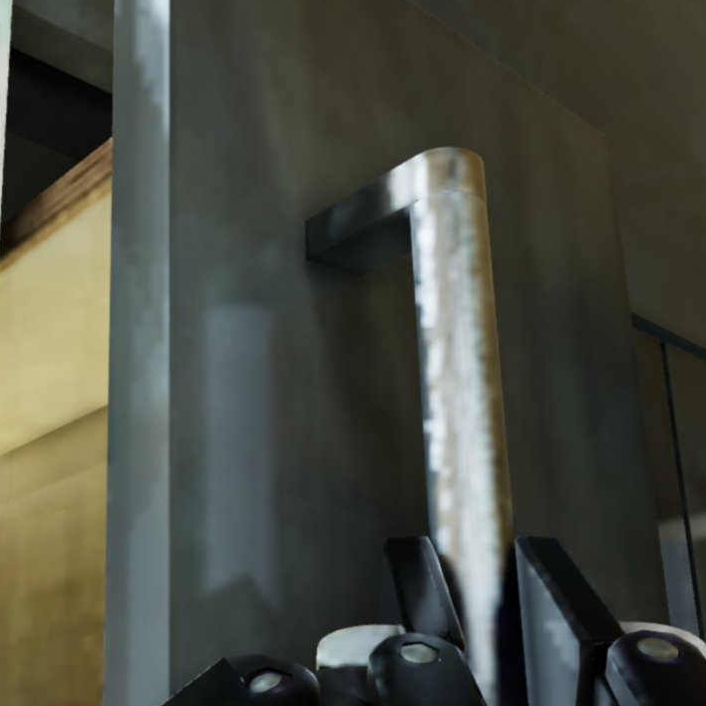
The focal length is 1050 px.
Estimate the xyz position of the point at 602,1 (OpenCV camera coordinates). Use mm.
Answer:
(114, -160, 509)

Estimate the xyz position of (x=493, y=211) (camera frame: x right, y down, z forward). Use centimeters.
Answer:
(3.3, -3.3, 25.6)

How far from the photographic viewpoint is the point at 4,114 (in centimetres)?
22.8

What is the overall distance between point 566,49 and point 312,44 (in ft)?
0.894

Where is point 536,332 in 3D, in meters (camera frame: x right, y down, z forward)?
(0.044, -0.004, 0.255)

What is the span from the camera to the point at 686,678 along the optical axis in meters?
0.121

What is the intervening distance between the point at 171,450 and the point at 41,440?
288 mm

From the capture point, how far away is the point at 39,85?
0.285 m

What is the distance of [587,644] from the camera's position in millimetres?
133

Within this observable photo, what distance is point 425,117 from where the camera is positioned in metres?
0.246

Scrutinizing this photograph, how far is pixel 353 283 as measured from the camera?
21.0 cm

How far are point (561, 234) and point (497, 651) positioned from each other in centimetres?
14.8

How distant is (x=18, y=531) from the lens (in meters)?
0.430

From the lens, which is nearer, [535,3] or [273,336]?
[273,336]

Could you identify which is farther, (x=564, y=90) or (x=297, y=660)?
(x=564, y=90)

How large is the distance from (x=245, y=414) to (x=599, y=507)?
11.1cm

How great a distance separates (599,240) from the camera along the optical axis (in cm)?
29.2

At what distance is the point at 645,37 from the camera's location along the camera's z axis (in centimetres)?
53.5

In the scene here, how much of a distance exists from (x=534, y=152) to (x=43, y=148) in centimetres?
12.8

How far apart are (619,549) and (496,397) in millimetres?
102
